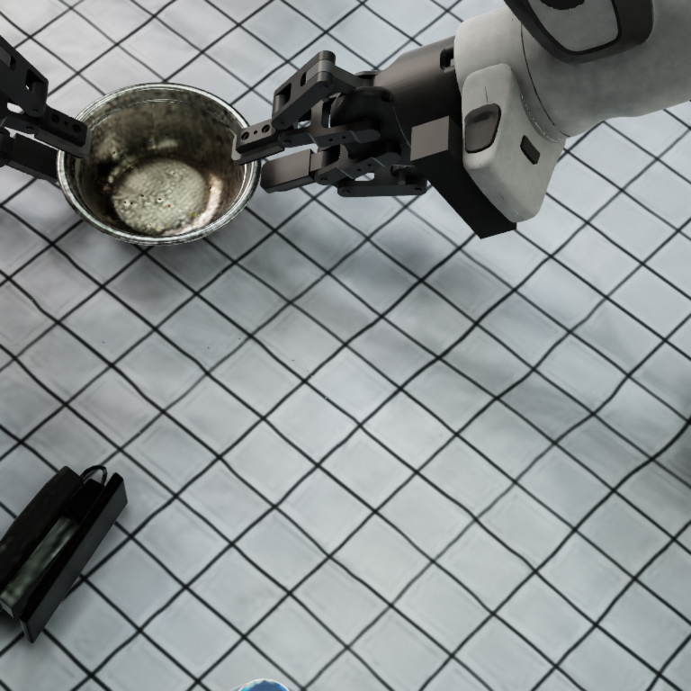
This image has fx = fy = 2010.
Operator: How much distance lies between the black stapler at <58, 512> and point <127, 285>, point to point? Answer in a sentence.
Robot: From the black stapler at <58, 512> to point <127, 285> it is 0.19 m.
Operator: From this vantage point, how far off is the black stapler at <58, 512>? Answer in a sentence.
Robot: The black stapler at <58, 512> has a depth from the camera of 1.20 m.
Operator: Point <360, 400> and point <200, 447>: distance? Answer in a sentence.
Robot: As the crow flies, point <360, 400> to point <200, 447> is 0.11 m.
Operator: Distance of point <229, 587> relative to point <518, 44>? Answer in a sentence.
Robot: The straight-line distance between point <518, 44> and point <229, 587> is 0.37 m.
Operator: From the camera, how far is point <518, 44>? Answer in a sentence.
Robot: The range from the camera to point <518, 44> is 1.19 m.
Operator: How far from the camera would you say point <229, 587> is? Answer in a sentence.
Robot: Measured from the camera, point <229, 587> is 1.20 m away.
